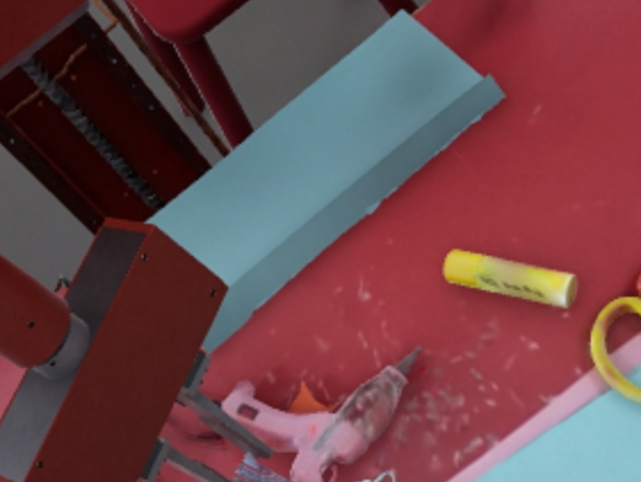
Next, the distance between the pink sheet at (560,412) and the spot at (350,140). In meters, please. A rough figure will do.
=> 0.3 m
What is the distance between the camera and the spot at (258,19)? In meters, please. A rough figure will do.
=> 2.2 m
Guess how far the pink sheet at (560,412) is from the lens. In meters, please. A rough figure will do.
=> 0.9 m
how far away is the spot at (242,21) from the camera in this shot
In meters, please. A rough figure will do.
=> 2.2 m
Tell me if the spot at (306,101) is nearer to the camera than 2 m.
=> yep
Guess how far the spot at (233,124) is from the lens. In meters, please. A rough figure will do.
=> 1.8 m
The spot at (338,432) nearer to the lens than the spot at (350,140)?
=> yep
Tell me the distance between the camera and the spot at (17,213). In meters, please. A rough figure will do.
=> 2.2 m
